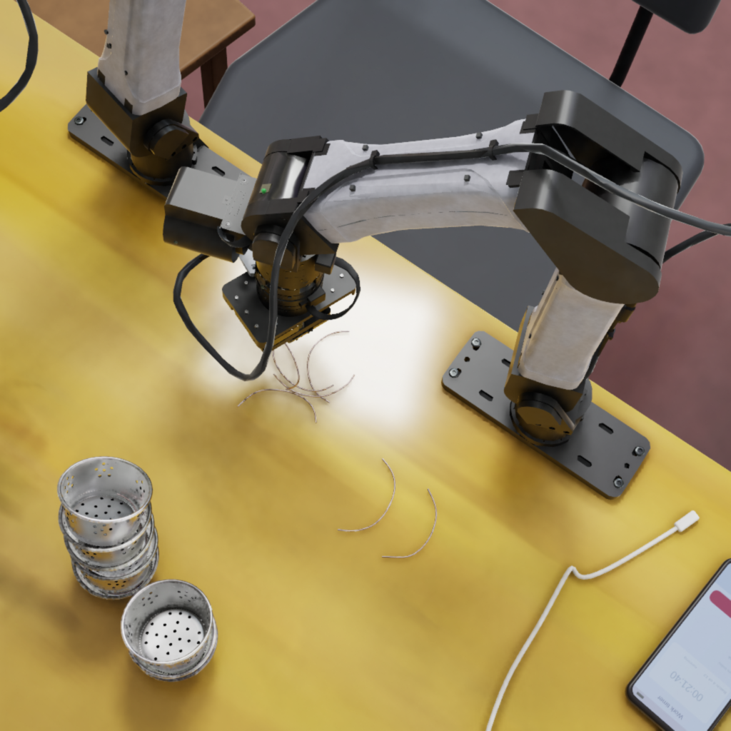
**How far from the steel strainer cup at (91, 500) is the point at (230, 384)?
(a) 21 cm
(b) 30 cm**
a

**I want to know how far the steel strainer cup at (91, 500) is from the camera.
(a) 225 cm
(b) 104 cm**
b

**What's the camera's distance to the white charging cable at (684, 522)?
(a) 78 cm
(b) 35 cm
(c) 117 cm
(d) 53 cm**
c

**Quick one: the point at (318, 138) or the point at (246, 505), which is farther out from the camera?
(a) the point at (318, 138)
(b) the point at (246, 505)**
b

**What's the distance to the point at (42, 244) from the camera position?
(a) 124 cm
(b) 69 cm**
a

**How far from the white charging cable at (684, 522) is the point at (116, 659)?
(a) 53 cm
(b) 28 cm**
a

